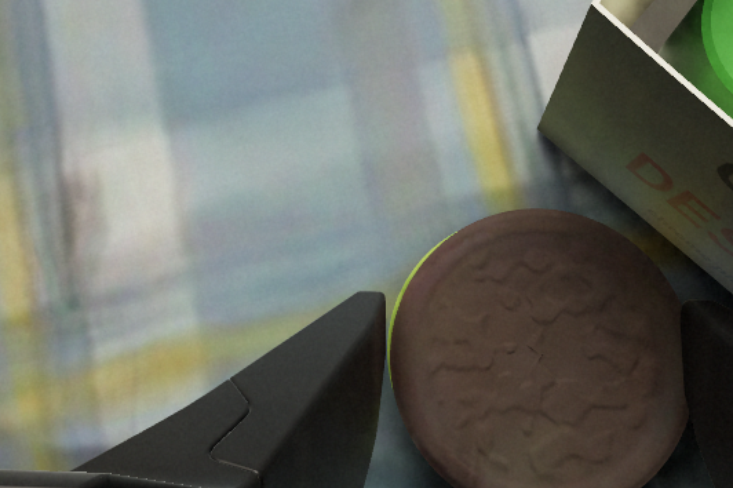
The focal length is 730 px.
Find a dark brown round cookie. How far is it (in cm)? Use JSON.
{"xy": [543, 430], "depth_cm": 10.5}
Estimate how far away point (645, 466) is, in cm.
10.3
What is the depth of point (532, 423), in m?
0.105
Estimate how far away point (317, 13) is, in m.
0.140
